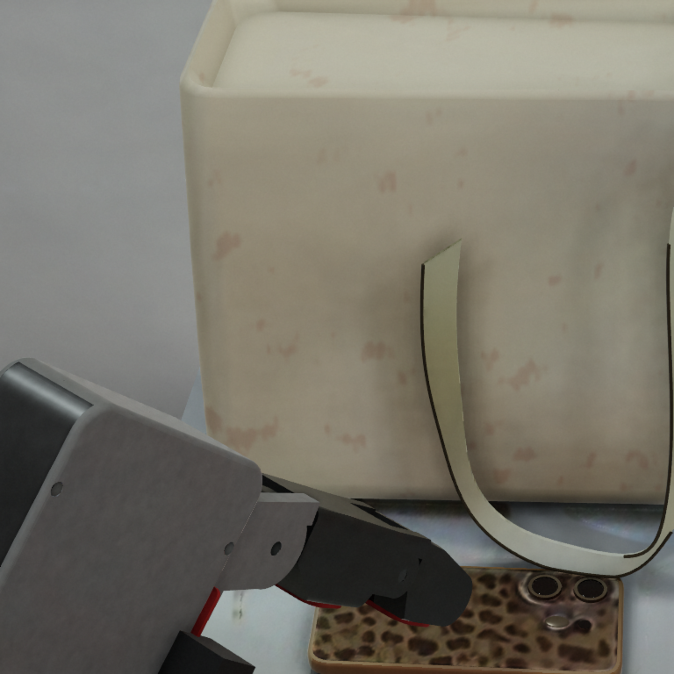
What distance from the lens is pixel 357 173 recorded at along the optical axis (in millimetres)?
1062

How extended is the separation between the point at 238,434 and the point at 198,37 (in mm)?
206

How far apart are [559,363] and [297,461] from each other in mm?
150

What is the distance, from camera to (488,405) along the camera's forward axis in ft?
3.667

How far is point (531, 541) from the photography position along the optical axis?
3.640 ft

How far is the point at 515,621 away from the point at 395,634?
5.9cm

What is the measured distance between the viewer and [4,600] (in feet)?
2.414

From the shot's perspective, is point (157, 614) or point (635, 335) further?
point (635, 335)

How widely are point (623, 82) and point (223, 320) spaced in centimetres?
23.1

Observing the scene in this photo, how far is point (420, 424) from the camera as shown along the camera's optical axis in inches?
44.45

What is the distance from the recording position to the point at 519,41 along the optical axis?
110.2 centimetres

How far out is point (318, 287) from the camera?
3.588 ft

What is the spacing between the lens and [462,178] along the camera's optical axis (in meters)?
1.056

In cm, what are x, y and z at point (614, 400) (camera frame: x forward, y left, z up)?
(110.8, -13.9, -3.2)

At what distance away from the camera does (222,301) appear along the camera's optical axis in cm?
110.4

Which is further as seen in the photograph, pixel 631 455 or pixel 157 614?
pixel 631 455

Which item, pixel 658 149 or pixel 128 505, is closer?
pixel 128 505

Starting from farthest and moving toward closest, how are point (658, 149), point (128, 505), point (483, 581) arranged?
point (483, 581), point (658, 149), point (128, 505)

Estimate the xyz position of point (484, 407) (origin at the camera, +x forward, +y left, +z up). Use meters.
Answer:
(1.119, -0.075, -0.036)

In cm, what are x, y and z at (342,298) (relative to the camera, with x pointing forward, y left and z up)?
(109.5, -0.3, 1.9)

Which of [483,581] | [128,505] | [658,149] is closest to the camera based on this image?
[128,505]

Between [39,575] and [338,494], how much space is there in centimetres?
43.3

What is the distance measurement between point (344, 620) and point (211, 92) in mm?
267
